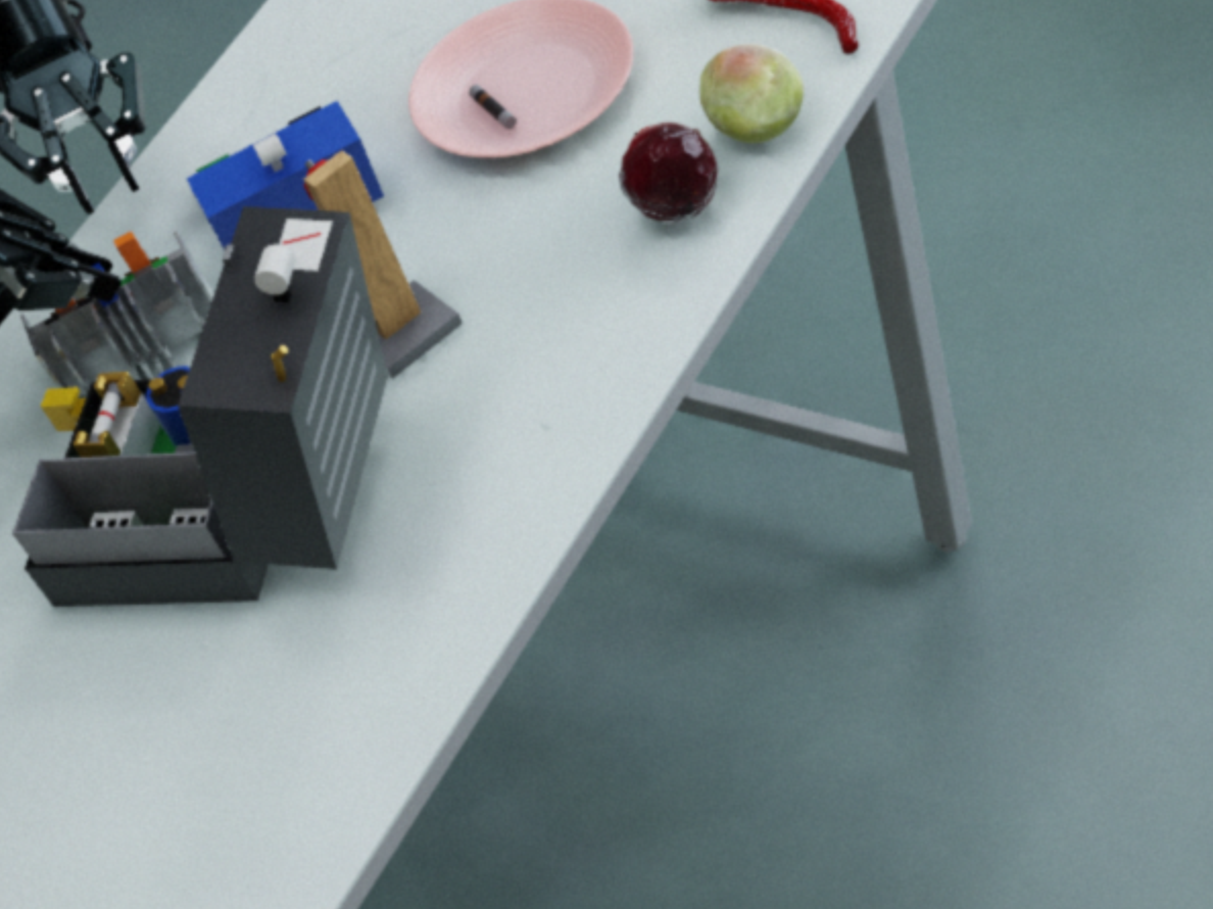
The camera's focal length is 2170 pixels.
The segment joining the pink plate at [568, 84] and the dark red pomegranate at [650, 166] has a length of 0.7 feet.
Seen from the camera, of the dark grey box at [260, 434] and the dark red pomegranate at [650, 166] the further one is the dark red pomegranate.
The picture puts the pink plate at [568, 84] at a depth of 5.9 feet.
